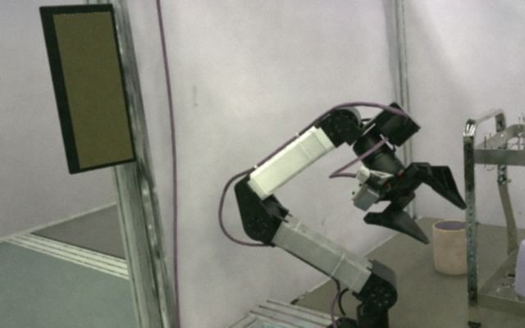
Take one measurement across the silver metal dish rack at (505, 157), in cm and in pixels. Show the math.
Actual size ≈ 40.0 cm
Edge pixels: (494, 108), (494, 310)
Size in pixels = 310 - 108 = 202 px
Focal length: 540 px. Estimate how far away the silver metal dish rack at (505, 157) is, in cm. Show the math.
Distance = focal length * actual size / size in pixels = 540 * 40.0 / 202 = 106.9 cm
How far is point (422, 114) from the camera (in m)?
1.745
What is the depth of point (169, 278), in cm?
105.6
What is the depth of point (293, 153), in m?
1.012
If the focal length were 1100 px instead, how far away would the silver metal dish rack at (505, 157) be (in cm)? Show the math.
Distance = focal length * actual size / size in pixels = 1100 * 40.0 / 202 = 217.8 cm
